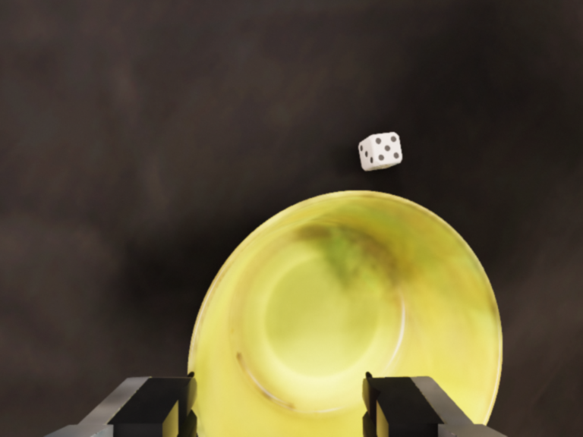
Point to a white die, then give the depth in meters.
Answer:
[376,151], 0.138 meters

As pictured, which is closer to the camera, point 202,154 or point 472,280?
point 472,280

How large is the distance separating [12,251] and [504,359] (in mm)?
263

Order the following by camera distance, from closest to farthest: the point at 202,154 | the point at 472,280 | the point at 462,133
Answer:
the point at 472,280 → the point at 202,154 → the point at 462,133

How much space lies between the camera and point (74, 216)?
0.411ft

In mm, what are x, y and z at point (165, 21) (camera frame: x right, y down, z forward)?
(-61, -96, 135)

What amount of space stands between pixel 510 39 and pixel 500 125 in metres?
0.056

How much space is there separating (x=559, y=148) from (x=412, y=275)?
140 mm

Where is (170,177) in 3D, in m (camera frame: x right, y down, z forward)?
(-0.058, -0.020, 0.134)

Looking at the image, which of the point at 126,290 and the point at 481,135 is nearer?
the point at 126,290

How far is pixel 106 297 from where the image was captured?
12.7 cm

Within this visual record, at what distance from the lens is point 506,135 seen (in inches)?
6.81

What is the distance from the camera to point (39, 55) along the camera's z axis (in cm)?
12.4

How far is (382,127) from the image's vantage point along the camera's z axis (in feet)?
0.514

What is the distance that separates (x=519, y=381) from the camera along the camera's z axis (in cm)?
17.0

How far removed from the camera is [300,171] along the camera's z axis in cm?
14.6

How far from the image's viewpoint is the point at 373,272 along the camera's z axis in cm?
15.0

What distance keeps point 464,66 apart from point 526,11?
62mm
